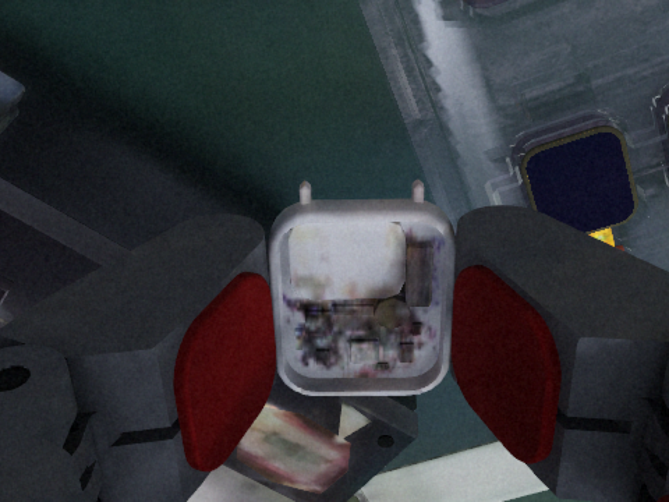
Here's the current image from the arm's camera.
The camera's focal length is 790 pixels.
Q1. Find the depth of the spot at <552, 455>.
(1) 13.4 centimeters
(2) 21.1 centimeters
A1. (1)

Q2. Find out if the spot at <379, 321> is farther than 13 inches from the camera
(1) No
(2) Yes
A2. (1)

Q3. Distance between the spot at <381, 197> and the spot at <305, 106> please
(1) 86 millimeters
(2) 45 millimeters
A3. (2)

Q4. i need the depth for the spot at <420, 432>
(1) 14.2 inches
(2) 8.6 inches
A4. (1)

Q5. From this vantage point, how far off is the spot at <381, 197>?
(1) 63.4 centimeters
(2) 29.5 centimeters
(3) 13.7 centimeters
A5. (2)

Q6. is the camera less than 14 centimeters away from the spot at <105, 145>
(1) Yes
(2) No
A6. (2)

